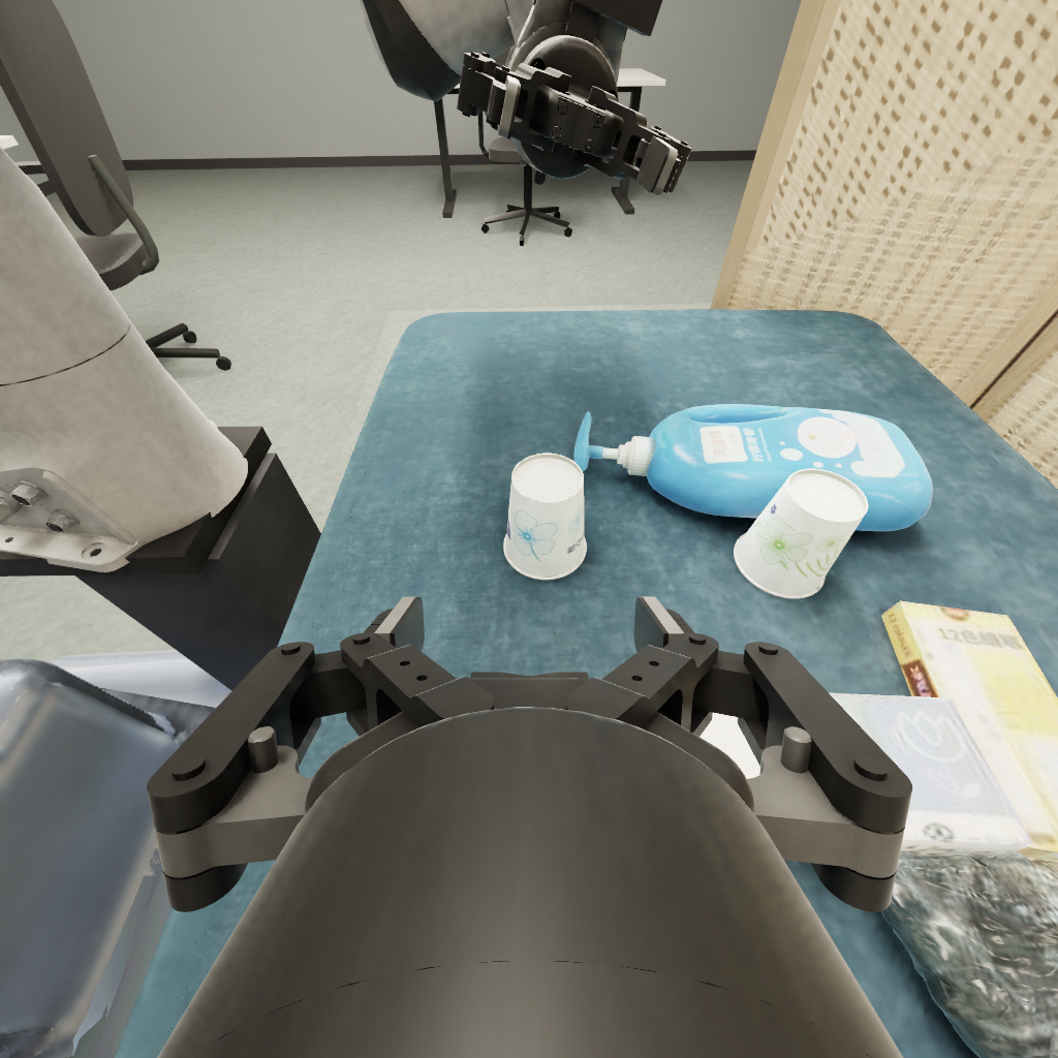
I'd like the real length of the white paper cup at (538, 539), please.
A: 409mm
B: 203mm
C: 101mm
C: 101mm
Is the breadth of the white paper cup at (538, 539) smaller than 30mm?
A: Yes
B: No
B: No
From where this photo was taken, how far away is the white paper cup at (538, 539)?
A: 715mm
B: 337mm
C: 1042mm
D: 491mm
B: 337mm
